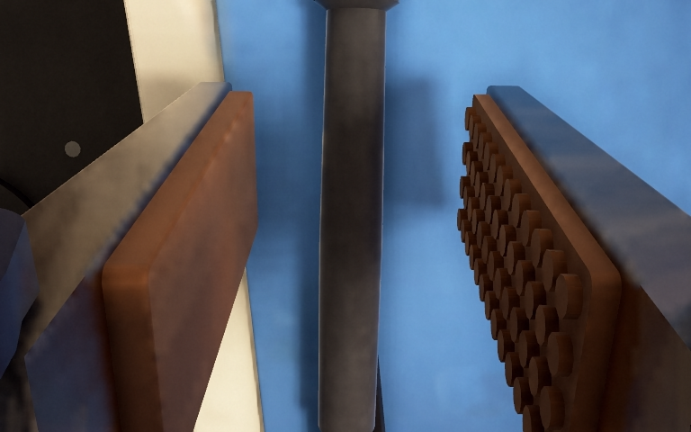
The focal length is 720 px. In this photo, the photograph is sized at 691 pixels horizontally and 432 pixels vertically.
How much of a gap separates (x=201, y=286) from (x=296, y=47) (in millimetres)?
58

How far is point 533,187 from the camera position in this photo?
6.3cm

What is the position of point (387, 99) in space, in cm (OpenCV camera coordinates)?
(0.7, -1.8, 11.3)

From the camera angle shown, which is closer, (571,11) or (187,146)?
(187,146)

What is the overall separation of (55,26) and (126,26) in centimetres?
5.4

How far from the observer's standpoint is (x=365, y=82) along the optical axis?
0.338 feet

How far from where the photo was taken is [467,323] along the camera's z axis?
4.71 inches

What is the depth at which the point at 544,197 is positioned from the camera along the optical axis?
60 millimetres

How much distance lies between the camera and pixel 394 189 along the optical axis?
116mm

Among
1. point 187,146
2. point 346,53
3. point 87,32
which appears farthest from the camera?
point 87,32

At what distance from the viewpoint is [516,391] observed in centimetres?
6.4

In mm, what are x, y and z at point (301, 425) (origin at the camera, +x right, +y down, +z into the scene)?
(-7, 36, 123)

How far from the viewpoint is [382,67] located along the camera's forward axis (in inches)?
4.13

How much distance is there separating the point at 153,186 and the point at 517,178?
0.034 meters

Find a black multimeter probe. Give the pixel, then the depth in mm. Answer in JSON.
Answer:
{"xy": [350, 401], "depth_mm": 111}

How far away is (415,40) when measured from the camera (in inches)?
4.41

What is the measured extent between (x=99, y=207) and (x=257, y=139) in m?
0.061

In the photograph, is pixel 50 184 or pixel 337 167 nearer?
pixel 337 167
